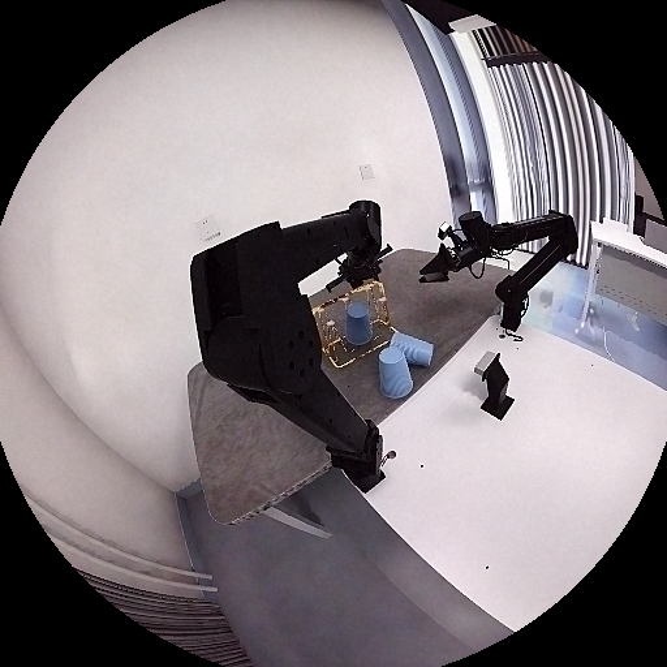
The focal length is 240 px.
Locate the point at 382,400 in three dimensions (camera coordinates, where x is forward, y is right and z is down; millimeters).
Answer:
(564, 119, 163)

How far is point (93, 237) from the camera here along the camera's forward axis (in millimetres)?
544

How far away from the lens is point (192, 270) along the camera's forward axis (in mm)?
166

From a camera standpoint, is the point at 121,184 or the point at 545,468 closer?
the point at 545,468

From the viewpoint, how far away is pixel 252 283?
13.8cm

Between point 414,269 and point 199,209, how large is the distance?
100.8 cm

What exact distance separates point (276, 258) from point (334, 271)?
1124mm

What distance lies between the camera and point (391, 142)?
1.113m

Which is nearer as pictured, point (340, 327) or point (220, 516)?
point (220, 516)

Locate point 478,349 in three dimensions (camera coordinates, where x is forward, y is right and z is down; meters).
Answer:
(0.582, 0.401, 0.045)

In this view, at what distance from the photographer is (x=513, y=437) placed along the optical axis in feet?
1.175

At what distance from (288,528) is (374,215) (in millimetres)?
1350

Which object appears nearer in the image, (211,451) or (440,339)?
(211,451)

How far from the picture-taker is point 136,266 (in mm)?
700

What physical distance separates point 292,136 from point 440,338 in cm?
106.5

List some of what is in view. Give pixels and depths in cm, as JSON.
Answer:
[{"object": "blue cup", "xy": [391, 381], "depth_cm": 53.3}]

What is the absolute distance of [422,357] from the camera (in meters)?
0.579

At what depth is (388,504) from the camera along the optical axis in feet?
1.153
